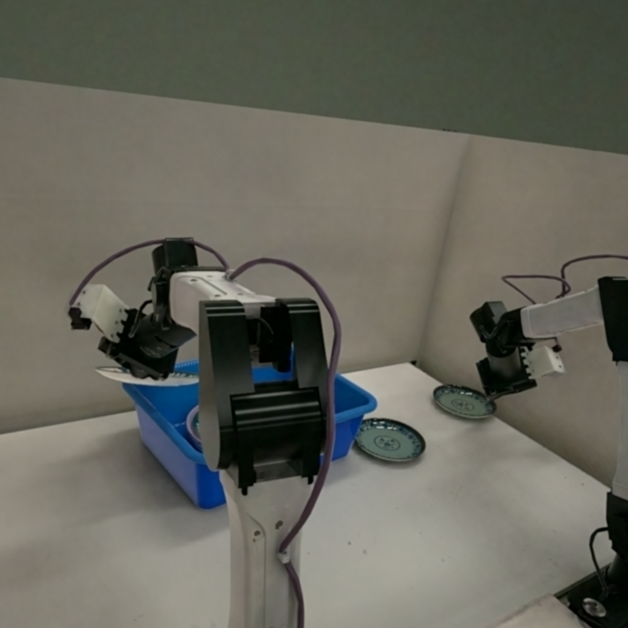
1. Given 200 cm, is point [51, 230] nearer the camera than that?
yes
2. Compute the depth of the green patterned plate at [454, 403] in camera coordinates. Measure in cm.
The range from the camera to the green patterned plate at [454, 403] is 131.9 cm.
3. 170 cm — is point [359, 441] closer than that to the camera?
yes
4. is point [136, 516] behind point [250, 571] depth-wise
yes
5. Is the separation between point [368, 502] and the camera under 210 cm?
yes
